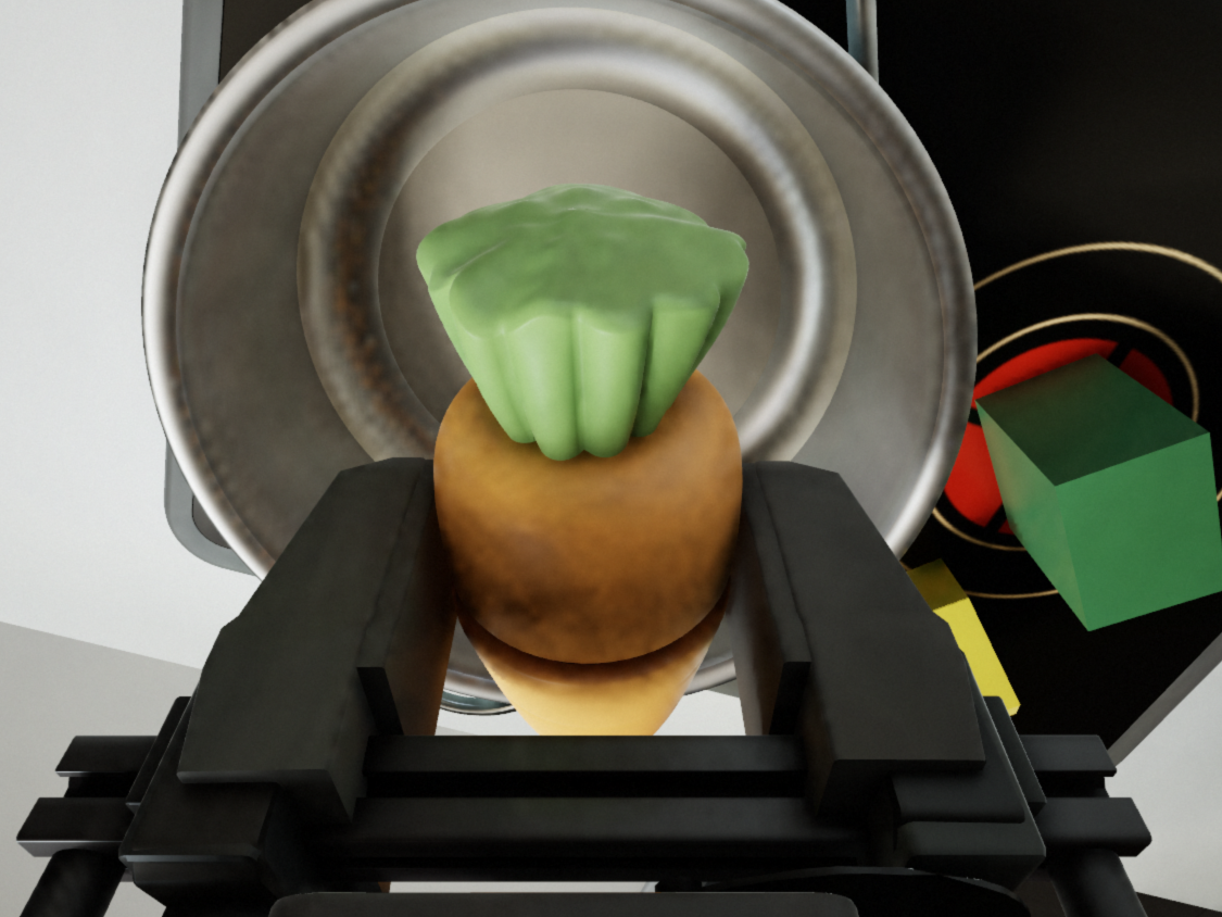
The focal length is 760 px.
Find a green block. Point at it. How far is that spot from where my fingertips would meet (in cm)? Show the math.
Where the fingertips would meet: at (592, 512), depth ≈ 10.5 cm
Green block: at (1129, 477), depth ≈ 13.6 cm
Forward = object depth − fingertip depth = 13.6 − 10.5 = 3.1 cm
Right of the fingertips ≈ 9.5 cm
Down from the fingertips ≈ -0.4 cm
Straight-line distance = √(forward² + right² + down²) = √(3.1² + 9.5² + (-0.4)²) = 10.0 cm
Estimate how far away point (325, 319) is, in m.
0.157
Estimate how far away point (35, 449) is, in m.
0.183
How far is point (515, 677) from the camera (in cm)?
9.0
